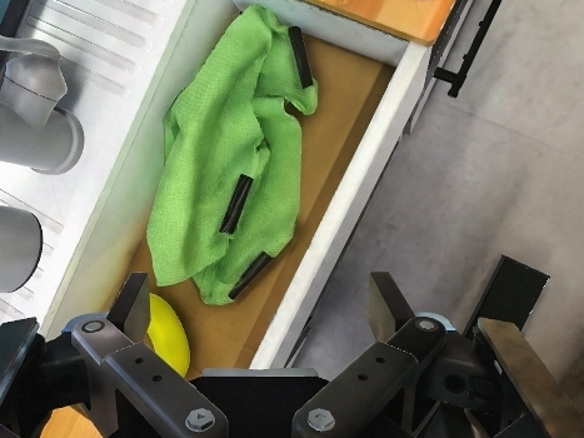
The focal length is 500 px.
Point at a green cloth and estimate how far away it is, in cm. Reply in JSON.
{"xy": [231, 120], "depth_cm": 40.5}
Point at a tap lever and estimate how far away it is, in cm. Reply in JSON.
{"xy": [25, 69], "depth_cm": 30.1}
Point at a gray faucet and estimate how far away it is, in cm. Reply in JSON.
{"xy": [5, 259], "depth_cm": 20.2}
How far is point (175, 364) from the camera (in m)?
0.400
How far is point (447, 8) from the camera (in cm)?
29.7
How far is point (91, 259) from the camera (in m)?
0.391
